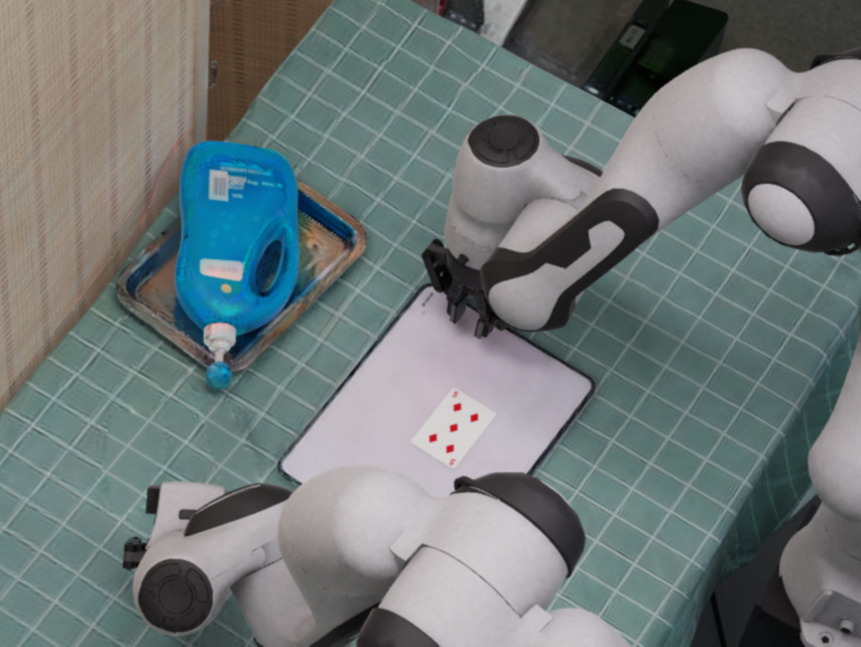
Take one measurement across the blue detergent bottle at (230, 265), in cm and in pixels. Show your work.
Real size ≈ 13.5 cm
Edge pixels: (176, 262), (298, 269)
Size in pixels = √((298 − 176)² + (269 − 262)²) = 122 px
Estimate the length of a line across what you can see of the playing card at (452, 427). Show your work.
Real size ≈ 5.6 cm
Edge pixels: (433, 412), (473, 444)
Size in pixels = √((473 − 433)² + (444 − 412)²) = 51 px
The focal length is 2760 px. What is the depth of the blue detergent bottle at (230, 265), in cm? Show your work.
Depth = focal length × real size ÷ size in pixels = 2760 × 13.5 ÷ 122 = 305.4 cm
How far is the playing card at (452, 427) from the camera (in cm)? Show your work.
Depth = focal length × real size ÷ size in pixels = 2760 × 5.6 ÷ 51 = 303.1 cm
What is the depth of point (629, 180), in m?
2.561
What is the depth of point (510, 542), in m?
2.213
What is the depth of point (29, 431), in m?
2.957
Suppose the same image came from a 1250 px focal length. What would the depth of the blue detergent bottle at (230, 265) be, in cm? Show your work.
Depth = focal length × real size ÷ size in pixels = 1250 × 13.5 ÷ 122 = 138.3 cm
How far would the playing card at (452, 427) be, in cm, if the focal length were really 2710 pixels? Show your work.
Depth = focal length × real size ÷ size in pixels = 2710 × 5.6 ÷ 51 = 297.6 cm
